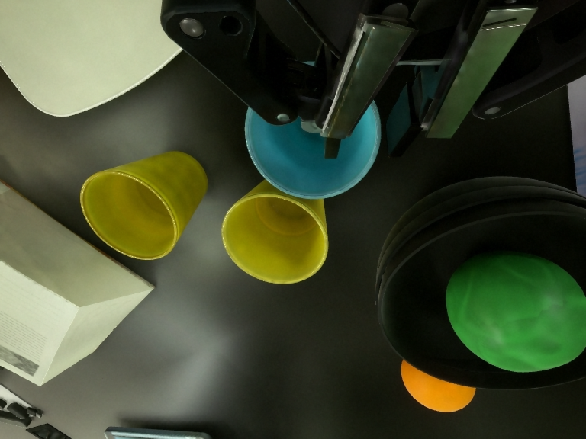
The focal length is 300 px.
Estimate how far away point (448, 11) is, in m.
0.073
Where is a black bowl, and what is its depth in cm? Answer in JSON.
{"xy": [414, 225], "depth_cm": 20.0}
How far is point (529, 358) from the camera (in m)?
0.178
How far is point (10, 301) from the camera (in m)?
0.333
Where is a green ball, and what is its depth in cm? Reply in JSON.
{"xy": [533, 311], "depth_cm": 17.5}
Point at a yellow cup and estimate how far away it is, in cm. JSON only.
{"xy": [298, 246], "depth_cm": 25.8}
